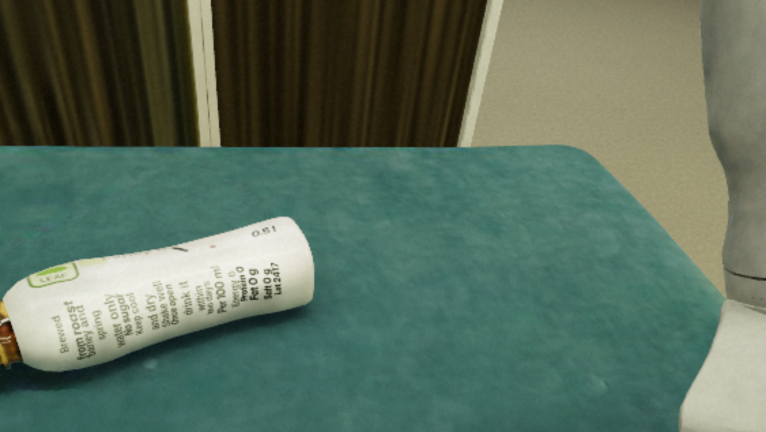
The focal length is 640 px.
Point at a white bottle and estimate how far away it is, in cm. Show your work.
Pixel: (108, 289)
Edge pixels: (137, 252), (159, 342)
Size in pixels = √((159 − 137)² + (342 − 252)²) = 93 px
Actual size ≈ 6.0 cm
Depth = focal length × actual size ÷ size in pixels = 640 × 6.0 ÷ 93 = 41.3 cm
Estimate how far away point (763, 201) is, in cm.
18.9
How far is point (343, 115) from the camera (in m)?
1.243
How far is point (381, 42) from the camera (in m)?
1.175
